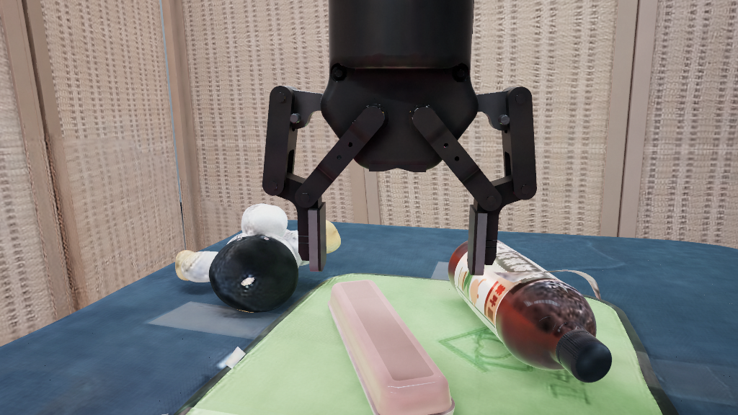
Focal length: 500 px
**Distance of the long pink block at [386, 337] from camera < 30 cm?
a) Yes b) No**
b) No

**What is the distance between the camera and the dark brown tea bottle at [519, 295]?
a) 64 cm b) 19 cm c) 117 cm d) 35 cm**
d) 35 cm

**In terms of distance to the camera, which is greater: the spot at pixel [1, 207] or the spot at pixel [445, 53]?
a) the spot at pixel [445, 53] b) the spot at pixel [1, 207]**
b) the spot at pixel [1, 207]

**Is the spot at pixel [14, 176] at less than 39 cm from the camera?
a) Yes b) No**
b) No

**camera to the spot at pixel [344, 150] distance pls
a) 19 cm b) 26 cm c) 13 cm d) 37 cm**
b) 26 cm

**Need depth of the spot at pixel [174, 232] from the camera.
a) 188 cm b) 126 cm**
b) 126 cm

